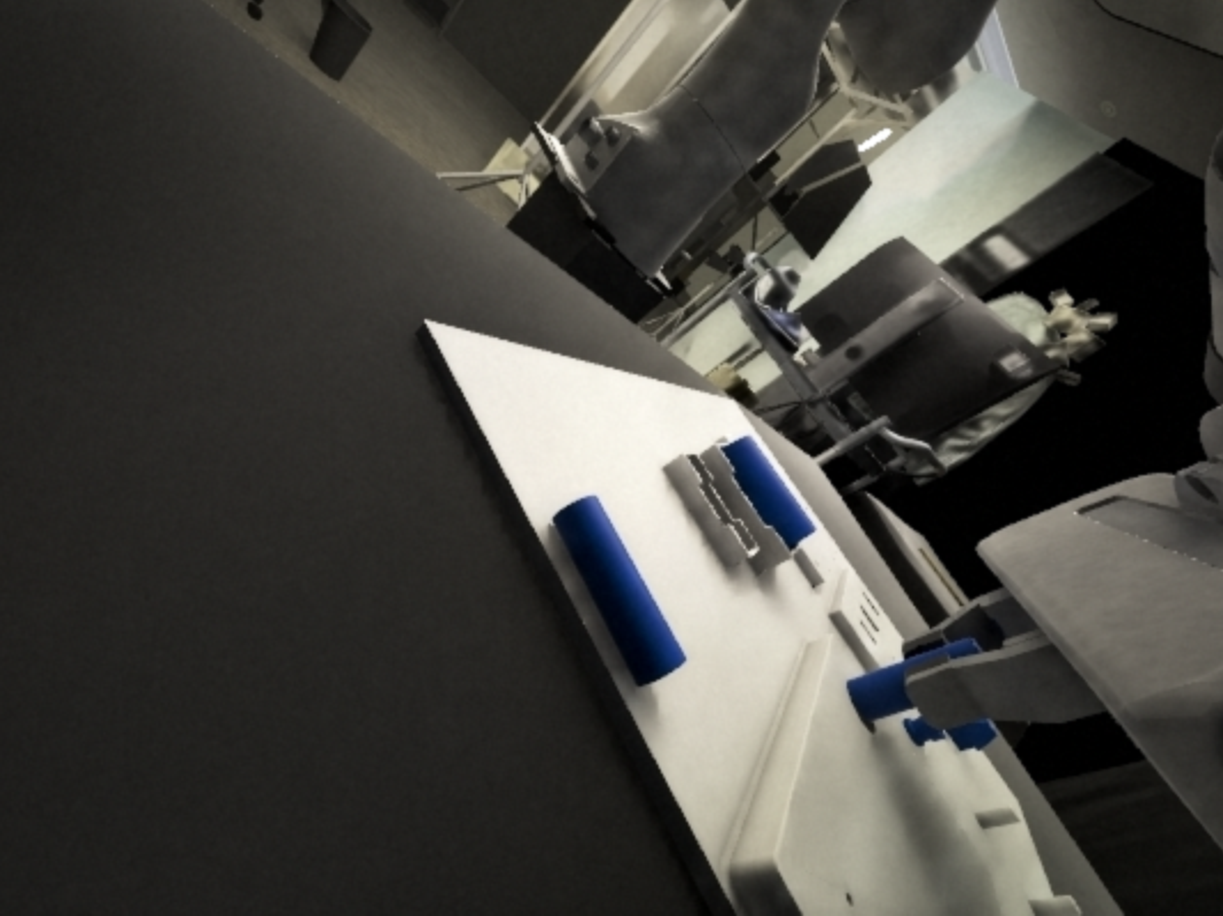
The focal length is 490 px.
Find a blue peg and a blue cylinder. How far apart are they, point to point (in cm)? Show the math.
Blue peg: pixel (879, 689), depth ≈ 19.2 cm
Blue cylinder: pixel (620, 577), depth ≈ 12.8 cm
Difference in the image plane ≈ 12.4 cm
Depth difference = 19.2 - 12.8 = 6.4 cm
Distance = sqrt(difference in the image plane^2 + depth difference^2) = sqrt(12.4^2 + 6.4^2) = 14.0 cm
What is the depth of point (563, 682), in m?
0.119
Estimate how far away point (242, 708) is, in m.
0.071
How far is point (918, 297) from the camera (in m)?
1.208
